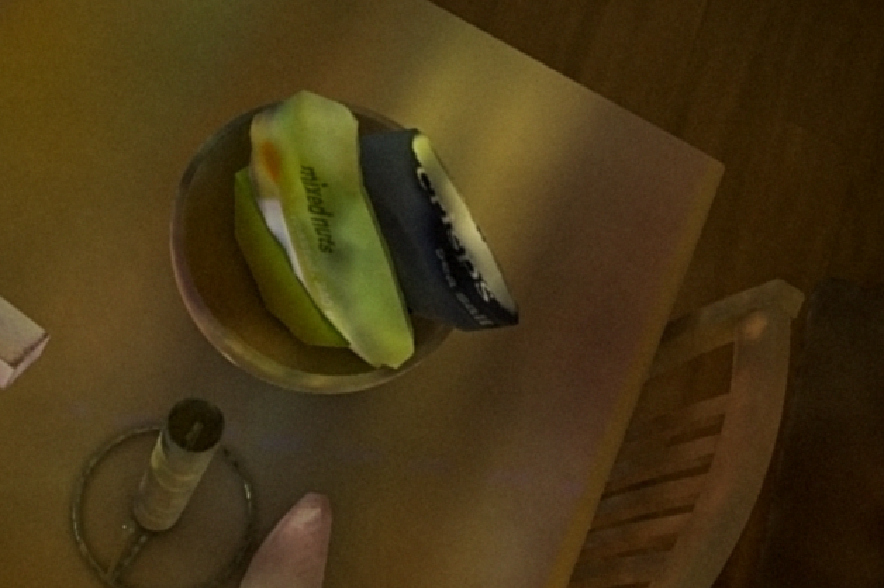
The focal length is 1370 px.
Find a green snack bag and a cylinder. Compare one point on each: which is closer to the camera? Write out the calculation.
Green snack bag: pixel (337, 279), depth ~ 114.3 cm
Cylinder: pixel (203, 425), depth ~ 102.3 cm
Compare the depths: 102.3 < 114.3
Answer: cylinder
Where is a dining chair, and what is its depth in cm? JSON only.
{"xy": [765, 318], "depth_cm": 135.3}
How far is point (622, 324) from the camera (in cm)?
141.4
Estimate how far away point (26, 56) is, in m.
1.34
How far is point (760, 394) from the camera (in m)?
1.31
